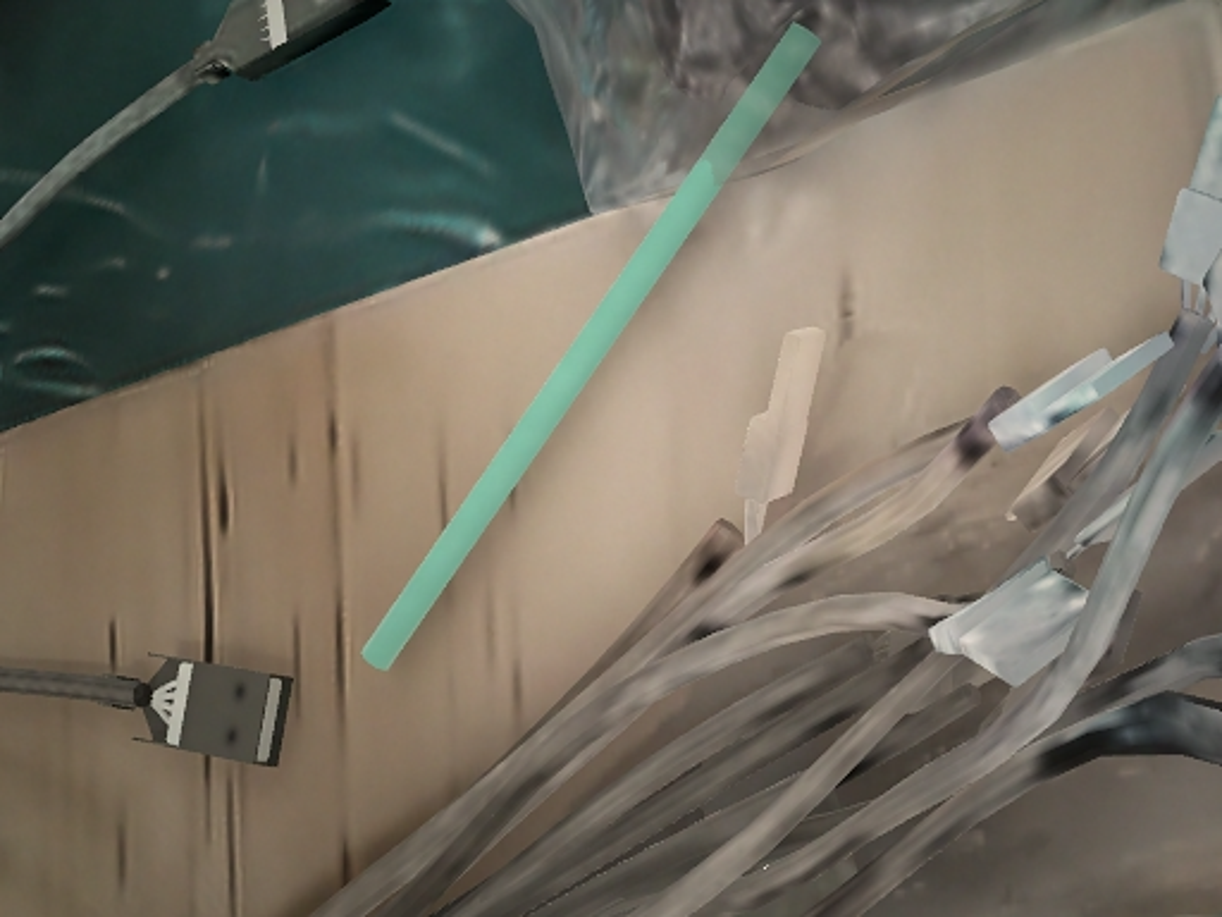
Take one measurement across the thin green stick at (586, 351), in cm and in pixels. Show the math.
True span ≈ 7.7 cm
Edge pixels: (372, 664), (710, 172)
Span in the image = √((710 − 372)² + (664 − 172)²) = 597 px
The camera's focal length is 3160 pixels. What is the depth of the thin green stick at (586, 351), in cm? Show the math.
Distance = focal length × true span / span in the image = 3160 × 7.7 / 597 = 40.8 cm
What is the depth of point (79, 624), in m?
0.452
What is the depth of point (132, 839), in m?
0.436
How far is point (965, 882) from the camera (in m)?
0.339
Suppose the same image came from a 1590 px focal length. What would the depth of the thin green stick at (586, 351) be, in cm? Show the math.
Distance = focal length × true span / span in the image = 1590 × 7.7 / 597 = 20.5 cm
